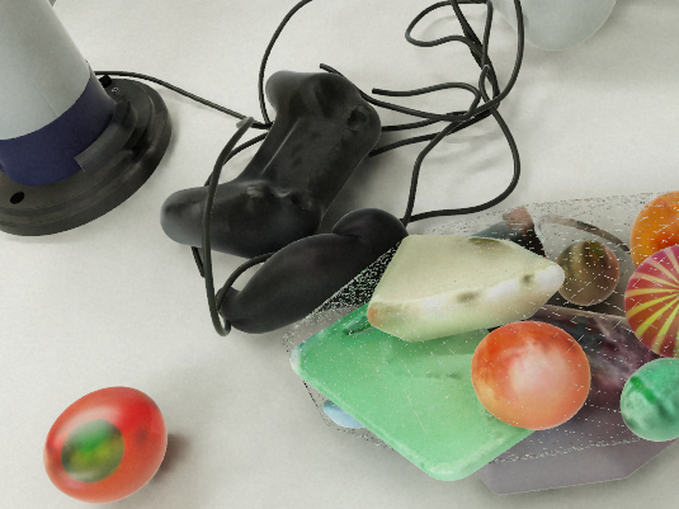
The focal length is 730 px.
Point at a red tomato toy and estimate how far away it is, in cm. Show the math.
Pixel: (99, 451)
Opposite edges: (47, 475), (163, 417)
Span in the image = sqrt((163 - 47)^2 + (475 - 417)^2) = 130 px
Real span: about 6.1 cm
Depth = focal length * real span / span in the image = 730 * 6.1 / 130 = 34.3 cm
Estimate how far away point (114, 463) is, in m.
0.351
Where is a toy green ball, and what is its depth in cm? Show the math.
Pixel: (672, 400)
Opposite edges: (663, 358), (663, 440)
Span in the image = 440 - 358 = 82 px
Real span: about 3.2 cm
Depth = focal length * real span / span in the image = 730 * 3.2 / 82 = 28.5 cm
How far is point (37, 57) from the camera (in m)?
0.466
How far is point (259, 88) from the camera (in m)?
0.541
